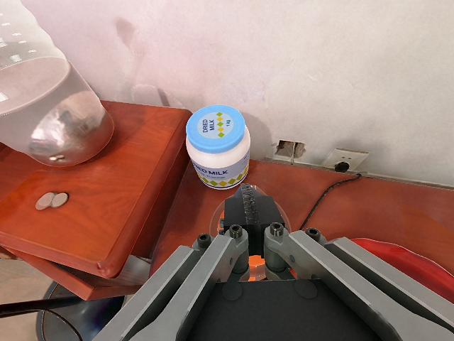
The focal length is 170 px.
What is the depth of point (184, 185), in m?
0.47
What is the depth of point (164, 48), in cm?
36.9
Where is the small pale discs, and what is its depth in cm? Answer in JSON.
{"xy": [45, 204], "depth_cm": 29.5}
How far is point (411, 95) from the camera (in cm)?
32.6
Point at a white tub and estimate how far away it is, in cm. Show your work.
Pixel: (207, 165)
Edges: (192, 164), (249, 154)
Apparent size = sqrt((249 - 192)^2 + (164 - 154)^2) = 58 px
True size: about 12.5 cm
Depth = focal length * true size / apparent size = 170 * 12.5 / 58 = 36.6 cm
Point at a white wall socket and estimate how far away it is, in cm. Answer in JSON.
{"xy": [345, 160], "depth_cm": 49.6}
